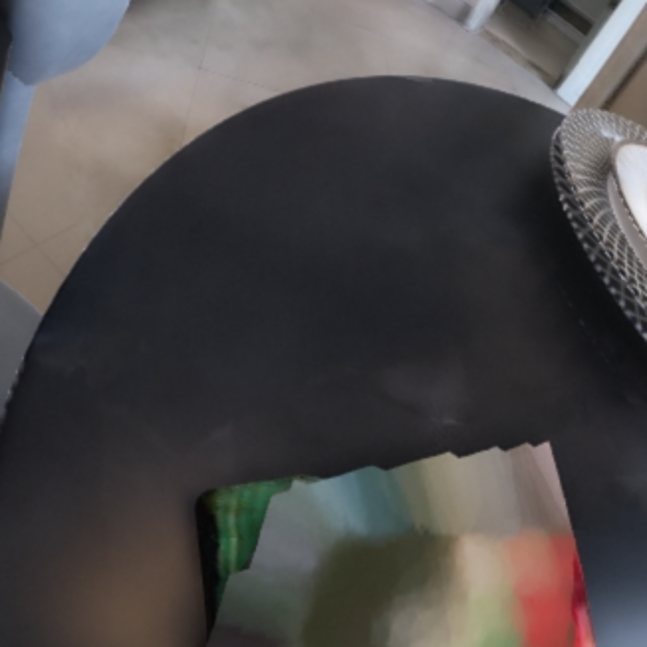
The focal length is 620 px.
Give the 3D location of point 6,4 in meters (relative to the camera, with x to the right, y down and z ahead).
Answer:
(-0.106, -0.110, 0.171)

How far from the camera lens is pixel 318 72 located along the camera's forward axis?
1838mm

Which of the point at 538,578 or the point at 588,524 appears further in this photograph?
the point at 588,524

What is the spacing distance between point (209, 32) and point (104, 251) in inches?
70.31

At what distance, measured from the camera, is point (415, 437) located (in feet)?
0.751

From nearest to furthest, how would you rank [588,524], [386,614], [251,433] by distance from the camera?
[386,614], [251,433], [588,524]

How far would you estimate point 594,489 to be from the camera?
0.252 m

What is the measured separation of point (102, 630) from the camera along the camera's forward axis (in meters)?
0.149

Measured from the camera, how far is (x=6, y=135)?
9.14 inches

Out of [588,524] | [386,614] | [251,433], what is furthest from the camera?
[588,524]

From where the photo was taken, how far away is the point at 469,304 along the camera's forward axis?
283 millimetres

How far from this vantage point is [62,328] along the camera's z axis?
19.5 cm

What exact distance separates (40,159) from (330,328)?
120.2 cm

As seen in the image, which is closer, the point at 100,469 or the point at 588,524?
the point at 100,469

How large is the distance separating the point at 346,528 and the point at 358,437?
0.136 ft

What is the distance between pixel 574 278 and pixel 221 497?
0.244 metres

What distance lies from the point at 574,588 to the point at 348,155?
229 mm

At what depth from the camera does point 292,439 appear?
208 mm

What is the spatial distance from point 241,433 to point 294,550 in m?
0.045

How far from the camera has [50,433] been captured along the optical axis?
174 mm

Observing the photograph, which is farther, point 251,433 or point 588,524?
point 588,524

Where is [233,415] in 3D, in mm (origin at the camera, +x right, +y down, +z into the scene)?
(-30, 31, 204)

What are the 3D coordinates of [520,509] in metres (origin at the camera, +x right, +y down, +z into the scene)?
(0.075, 0.069, 0.217)
